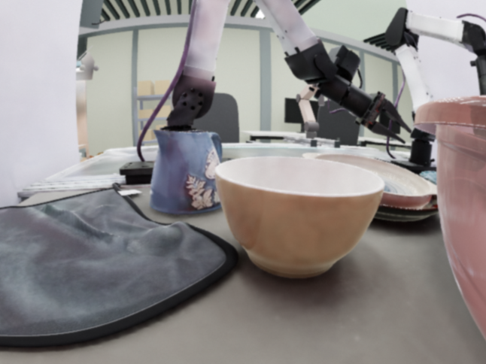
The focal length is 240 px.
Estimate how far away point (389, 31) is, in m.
0.435
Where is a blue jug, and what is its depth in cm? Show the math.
Pixel: (183, 156)
Edges: (185, 214), (186, 130)
Size in the image = √((186 − 185)² + (214 − 130)²) = 84 px
True size ≈ 9.0 cm
Distance = focal length × true size / size in the image = 240 × 9.0 / 84 = 25.7 cm
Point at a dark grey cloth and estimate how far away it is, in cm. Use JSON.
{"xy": [65, 242], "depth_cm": 17.6}
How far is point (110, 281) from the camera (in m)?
0.132
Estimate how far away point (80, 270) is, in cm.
13.9
